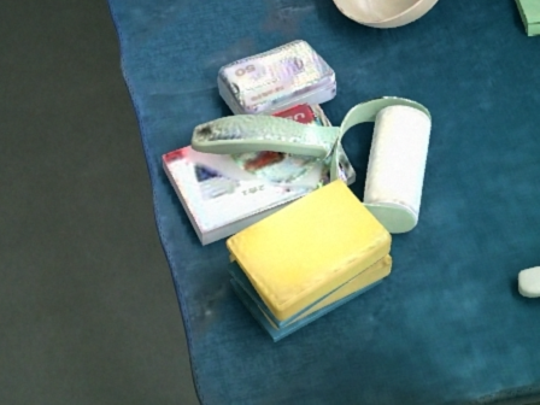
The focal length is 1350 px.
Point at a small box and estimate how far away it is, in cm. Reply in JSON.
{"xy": [253, 78], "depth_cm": 114.9}
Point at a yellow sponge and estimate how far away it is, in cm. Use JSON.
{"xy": [333, 251], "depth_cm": 99.7}
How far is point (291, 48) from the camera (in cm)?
116.7
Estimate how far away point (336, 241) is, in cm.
100.2
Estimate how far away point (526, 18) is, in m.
1.187
